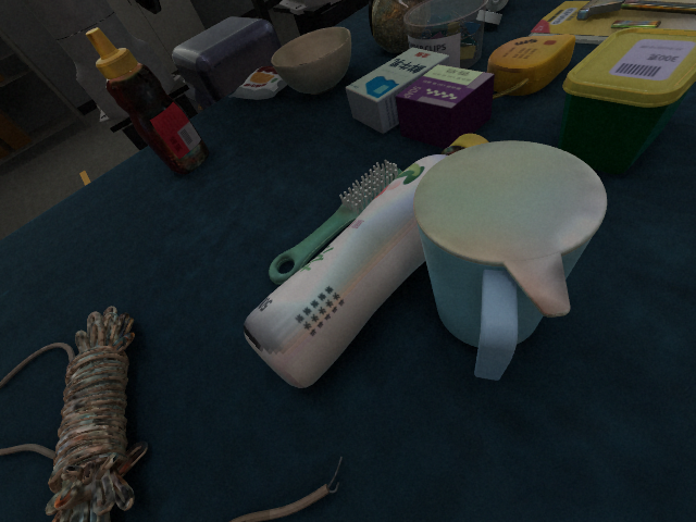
[request] Compare the depth of the point at (455, 134) and the white drink bottle seen at (381, 240). Which is farther?
[reply] The point at (455, 134).
[request] Compare the depth of the white snack packet seen at (252, 88) and the point at (545, 194). Which is farther?
[reply] The white snack packet seen at (252, 88).
[request] Compare the depth of the green tub seen at (598, 133) and the light blue pitcher seen at (469, 286). Which is farther?
[reply] The green tub.
[request] Compare the depth of the point at (454, 49) and the point at (556, 46). Which is farther?
[reply] The point at (454, 49).
[request] Compare the depth of the point at (169, 99) and the point at (74, 387). Which is farther?
[reply] The point at (169, 99).
[request] camera to the honey bottle seen at (147, 114) distance pls
[reply] Around 14.9 inches.
[request] Length of the straight line joining the light blue pitcher seen at (469, 286) and the white snack packet seen at (252, 88)?
[reply] Around 20.0 inches.
[request] Could you estimate how far the point at (501, 74) is from the camera?
[reply] Around 13.5 inches.
